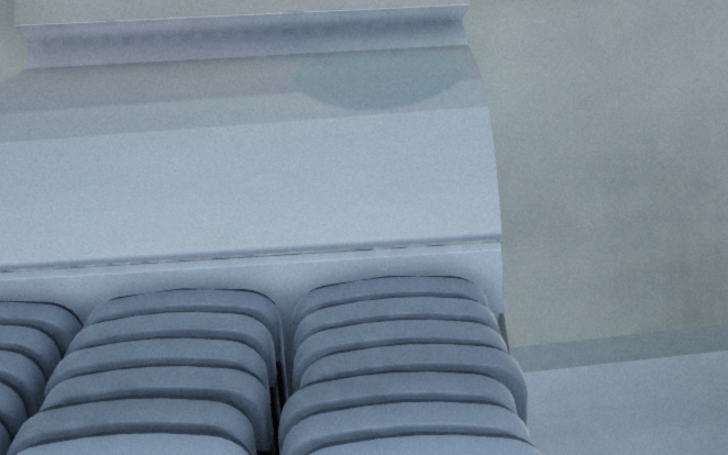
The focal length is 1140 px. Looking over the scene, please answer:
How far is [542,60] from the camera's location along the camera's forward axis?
15.28 inches

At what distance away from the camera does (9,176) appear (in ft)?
0.70

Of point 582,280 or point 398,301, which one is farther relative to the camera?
point 582,280

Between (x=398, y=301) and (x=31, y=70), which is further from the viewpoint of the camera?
(x=31, y=70)

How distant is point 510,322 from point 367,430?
0.28 metres

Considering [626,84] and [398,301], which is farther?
[626,84]

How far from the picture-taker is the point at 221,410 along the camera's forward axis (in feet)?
0.51

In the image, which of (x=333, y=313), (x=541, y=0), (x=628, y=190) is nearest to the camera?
(x=333, y=313)

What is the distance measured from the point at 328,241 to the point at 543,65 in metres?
0.21

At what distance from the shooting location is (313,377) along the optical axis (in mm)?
163

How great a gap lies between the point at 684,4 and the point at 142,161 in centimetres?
23.8

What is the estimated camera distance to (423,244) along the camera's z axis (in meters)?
0.20

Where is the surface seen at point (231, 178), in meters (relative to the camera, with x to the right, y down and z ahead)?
(-0.024, -0.009, 0.208)

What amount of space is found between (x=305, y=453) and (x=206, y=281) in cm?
5.5

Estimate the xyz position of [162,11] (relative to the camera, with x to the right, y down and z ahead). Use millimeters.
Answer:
(-48, -52, 272)

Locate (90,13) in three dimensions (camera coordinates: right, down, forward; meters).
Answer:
(-0.065, -0.051, 0.271)

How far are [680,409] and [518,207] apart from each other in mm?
90

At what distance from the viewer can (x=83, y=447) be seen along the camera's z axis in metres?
0.15

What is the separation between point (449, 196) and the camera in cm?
20.2

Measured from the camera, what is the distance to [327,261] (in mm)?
193

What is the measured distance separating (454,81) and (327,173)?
0.04 m

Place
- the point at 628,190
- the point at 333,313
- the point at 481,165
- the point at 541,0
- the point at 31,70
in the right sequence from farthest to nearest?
1. the point at 628,190
2. the point at 541,0
3. the point at 31,70
4. the point at 481,165
5. the point at 333,313

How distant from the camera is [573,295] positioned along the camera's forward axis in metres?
0.42
